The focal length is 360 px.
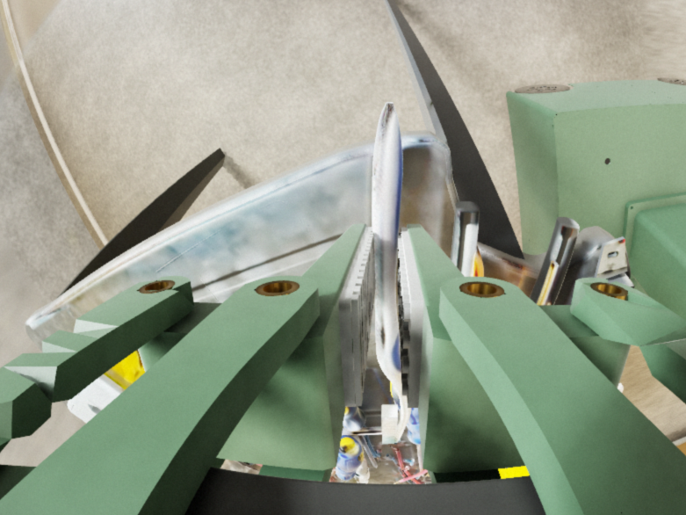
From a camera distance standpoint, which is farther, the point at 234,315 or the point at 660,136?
the point at 660,136

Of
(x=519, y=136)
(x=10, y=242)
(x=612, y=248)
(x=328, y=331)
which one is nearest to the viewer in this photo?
(x=328, y=331)

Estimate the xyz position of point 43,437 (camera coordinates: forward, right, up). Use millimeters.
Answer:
(706, -902, -490)

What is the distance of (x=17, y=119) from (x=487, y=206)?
1388 millimetres

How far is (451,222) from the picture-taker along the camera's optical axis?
181 millimetres

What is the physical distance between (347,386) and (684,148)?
29.36 inches

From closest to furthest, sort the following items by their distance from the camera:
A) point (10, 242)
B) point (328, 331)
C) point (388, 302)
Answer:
point (328, 331) → point (388, 302) → point (10, 242)

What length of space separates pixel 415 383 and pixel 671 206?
0.736 metres

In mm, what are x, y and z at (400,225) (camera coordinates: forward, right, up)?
(185, 30, 17)

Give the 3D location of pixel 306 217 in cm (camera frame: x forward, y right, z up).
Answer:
(18.9, -2.0, 2.1)

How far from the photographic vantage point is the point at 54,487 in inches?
0.55

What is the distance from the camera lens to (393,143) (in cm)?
9.5

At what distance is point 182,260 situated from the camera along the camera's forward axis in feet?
0.705

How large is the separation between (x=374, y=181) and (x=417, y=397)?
64 mm

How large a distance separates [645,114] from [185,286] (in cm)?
67.8

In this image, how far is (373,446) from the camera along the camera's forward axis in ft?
1.040

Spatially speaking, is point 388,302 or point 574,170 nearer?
point 388,302

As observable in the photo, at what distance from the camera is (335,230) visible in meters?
0.192

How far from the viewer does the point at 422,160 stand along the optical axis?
0.165 m

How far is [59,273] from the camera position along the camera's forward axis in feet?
3.064

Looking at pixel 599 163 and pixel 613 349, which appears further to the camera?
pixel 599 163

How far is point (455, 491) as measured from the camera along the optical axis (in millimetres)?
20

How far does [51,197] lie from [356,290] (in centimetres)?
134.7
